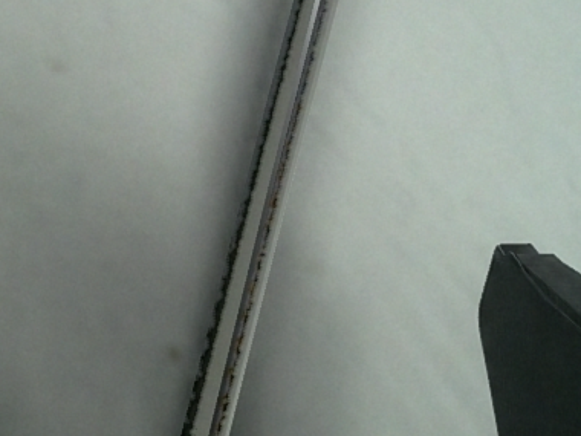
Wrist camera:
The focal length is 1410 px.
**Estimate the camera's range to the surface at (37,404). In m, please. No need to be exact.**
approximately 0.21 m

**How far does the surface at (370,361) lie from the point of view of this shot, in m? No need to be exact.**
approximately 0.22 m

**Estimate the camera's range to the surface at (227,22). In m, please. No need to be exact.**
approximately 0.21 m

**I want to know how far the surface at (159,297) is from the camera. In m, please. No need to be exact.**
approximately 0.21 m

**Estimate depth: the surface at (451,271). In m, please. No need to be exact.**
approximately 0.22 m

**I'd like to know the distance between the surface at (159,297) and the surface at (392,16). In m, please. No need to be exact.**
approximately 0.06 m

**the camera and the surface at (405,427) less than 0.44 m apart?**
yes

